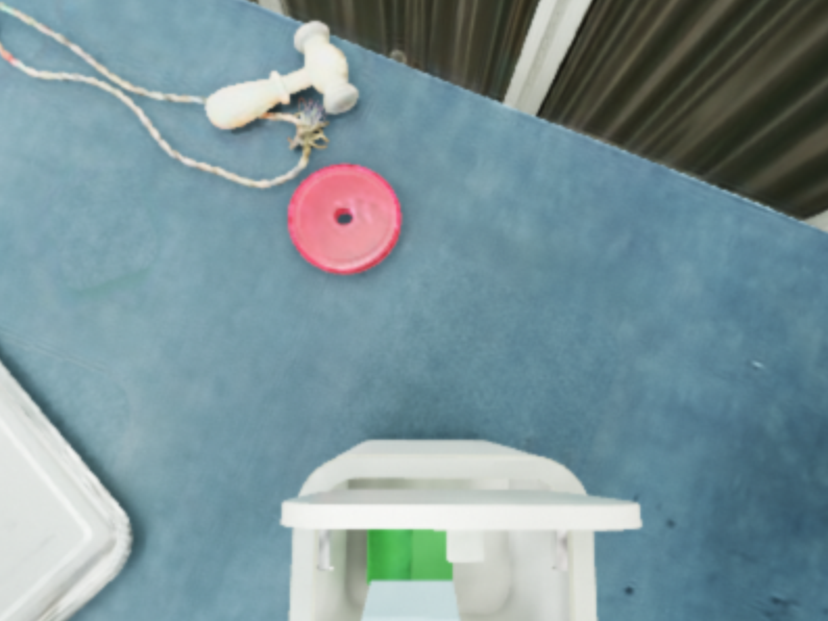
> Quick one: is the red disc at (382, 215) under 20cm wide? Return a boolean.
True
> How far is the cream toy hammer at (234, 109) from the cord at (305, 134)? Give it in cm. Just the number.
6.0
